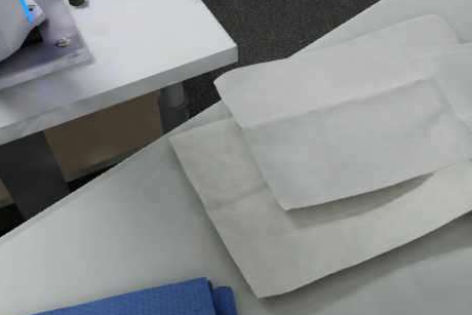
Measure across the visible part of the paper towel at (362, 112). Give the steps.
Real size ~ 15.1 cm
Endpoints: (248, 145), (442, 90)
Size in pixels = sqrt((442 - 248)**2 + (145 - 90)**2) = 202 px
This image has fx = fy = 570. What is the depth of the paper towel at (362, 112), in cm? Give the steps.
Depth = focal length * real size / size in pixels = 570 * 15.1 / 202 = 42.6 cm
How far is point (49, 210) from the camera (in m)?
0.398
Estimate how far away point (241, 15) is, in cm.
196.4
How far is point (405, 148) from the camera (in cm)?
39.4
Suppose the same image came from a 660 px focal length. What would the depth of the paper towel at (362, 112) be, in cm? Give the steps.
Depth = focal length * real size / size in pixels = 660 * 15.1 / 202 = 49.3 cm
